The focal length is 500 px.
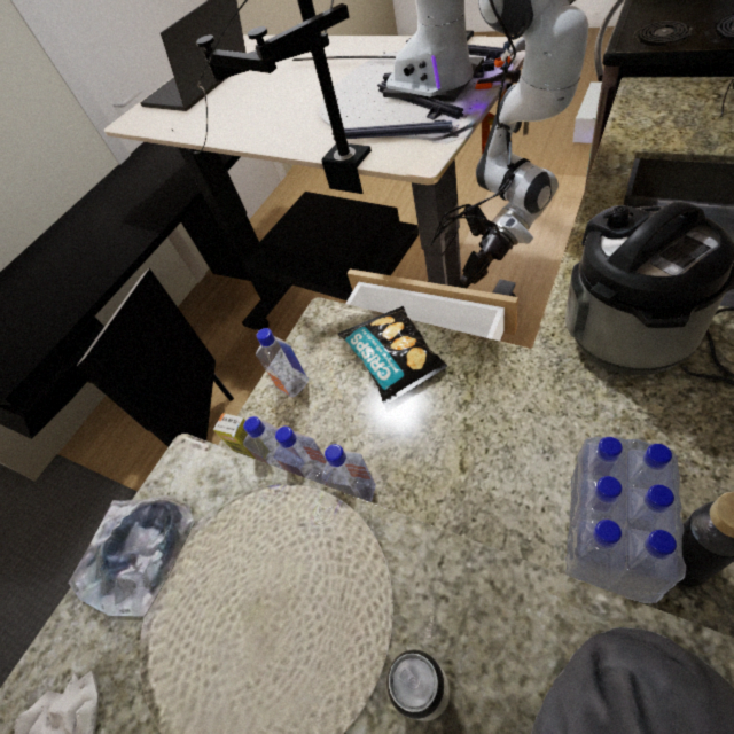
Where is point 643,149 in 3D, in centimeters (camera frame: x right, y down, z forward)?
(75.5, -59.2, 135.1)

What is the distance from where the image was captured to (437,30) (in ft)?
3.76

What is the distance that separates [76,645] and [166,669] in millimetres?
169

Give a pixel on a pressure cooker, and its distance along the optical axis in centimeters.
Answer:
(638, 268), 80.6 centimeters

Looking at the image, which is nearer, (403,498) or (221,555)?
(221,555)

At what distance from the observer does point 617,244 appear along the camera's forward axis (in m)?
0.84

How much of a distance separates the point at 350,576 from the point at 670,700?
0.41 metres

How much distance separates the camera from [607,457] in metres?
0.70

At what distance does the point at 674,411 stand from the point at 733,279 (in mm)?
246

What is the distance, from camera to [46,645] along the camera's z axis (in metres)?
0.78

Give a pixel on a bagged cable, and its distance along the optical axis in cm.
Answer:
[137, 551], 81.1 cm

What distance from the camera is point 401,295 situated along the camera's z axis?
4.276 feet

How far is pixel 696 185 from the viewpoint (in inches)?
53.48

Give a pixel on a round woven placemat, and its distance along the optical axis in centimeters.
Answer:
(257, 578), 76.3 centimeters

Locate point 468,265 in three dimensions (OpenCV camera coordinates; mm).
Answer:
(254, -254, 1242)

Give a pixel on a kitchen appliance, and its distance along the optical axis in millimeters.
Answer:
(616,341), 888 millimeters

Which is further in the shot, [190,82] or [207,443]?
[190,82]

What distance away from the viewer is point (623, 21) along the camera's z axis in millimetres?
1653

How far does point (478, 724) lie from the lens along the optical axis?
0.60 metres

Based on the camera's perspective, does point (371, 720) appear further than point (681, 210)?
No

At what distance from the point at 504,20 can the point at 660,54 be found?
95.4 centimetres
